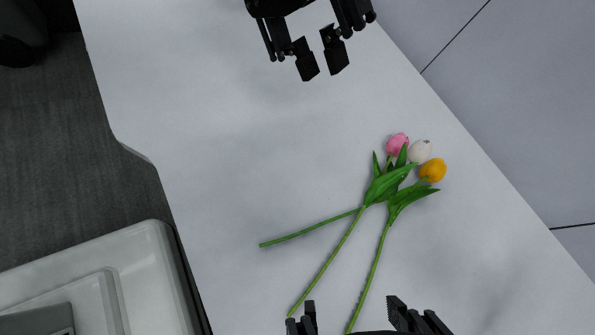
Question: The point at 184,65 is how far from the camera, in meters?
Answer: About 0.363 meters.

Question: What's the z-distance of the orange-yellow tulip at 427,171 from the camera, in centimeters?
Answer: Estimated at 36.1 centimeters.

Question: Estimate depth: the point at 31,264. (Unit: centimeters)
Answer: 54.6 centimeters.

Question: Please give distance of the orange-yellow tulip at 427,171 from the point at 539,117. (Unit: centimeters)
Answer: About 22.7 centimeters.

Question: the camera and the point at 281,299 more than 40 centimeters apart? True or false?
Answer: false

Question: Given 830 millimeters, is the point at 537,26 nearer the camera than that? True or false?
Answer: true

